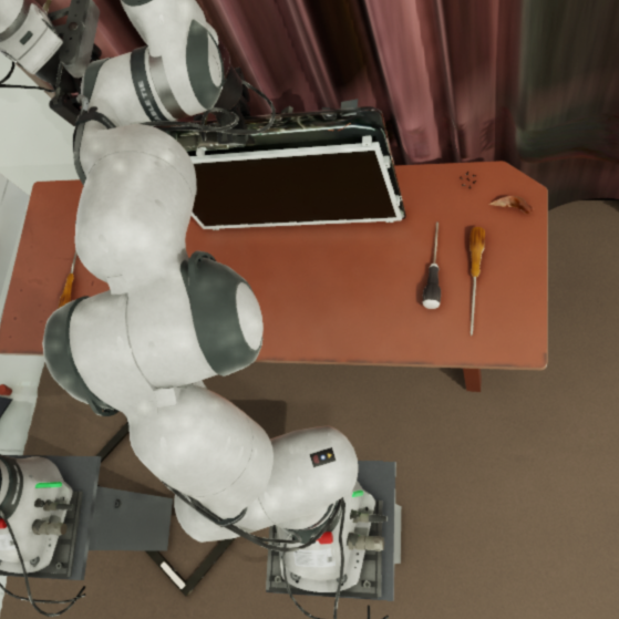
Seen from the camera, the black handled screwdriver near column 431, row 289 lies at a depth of 1.29 m.
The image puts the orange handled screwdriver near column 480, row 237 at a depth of 1.31 m.
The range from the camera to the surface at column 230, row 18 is 1.13 m.
